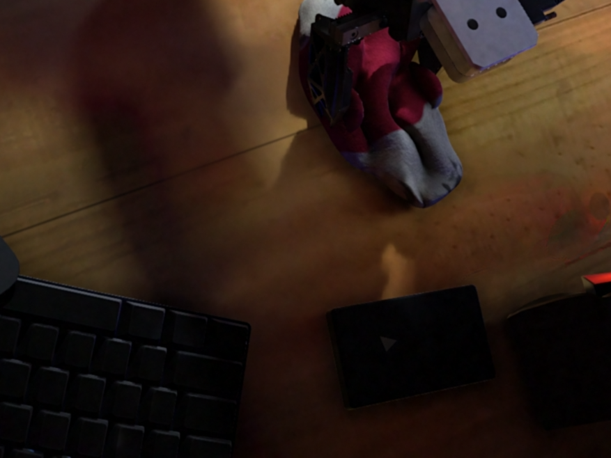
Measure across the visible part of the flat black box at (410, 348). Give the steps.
Real size ≈ 5.6 cm
Endpoints: (400, 296), (420, 394)
Size in pixels = √((420 - 400)² + (394 - 296)²) = 100 px
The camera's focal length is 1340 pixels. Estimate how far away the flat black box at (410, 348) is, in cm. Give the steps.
Distance from the camera = focal length × real size / size in pixels = 1340 × 5.6 / 100 = 75.0 cm
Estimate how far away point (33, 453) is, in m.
0.637
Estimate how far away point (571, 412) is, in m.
0.758
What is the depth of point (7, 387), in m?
0.643
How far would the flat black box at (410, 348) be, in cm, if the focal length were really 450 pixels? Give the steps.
Distance from the camera = focal length × real size / size in pixels = 450 × 5.6 / 100 = 25.2 cm
